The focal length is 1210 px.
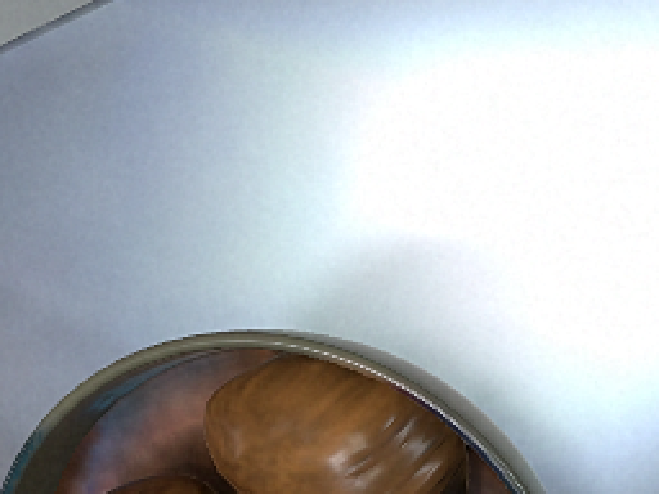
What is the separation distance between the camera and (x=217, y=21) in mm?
287

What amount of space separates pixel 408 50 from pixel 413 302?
0.181 ft

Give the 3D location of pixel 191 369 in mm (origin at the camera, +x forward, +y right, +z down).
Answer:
(208, -23, 21)

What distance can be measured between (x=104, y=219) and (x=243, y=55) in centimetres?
5.4

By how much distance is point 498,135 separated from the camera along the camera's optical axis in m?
0.264

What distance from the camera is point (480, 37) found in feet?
0.863

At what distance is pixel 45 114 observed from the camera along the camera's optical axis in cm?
30.9

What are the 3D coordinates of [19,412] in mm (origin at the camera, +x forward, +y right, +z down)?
(324, -78, 43)

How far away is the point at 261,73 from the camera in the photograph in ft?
0.933

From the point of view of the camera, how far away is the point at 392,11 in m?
0.270

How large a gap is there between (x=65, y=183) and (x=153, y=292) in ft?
0.109

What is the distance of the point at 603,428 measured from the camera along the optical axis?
0.262 metres

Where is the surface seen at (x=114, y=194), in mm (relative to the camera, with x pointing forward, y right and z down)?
(304, -50, -12)

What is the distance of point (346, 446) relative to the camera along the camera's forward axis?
183mm

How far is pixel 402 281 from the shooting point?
27.7cm
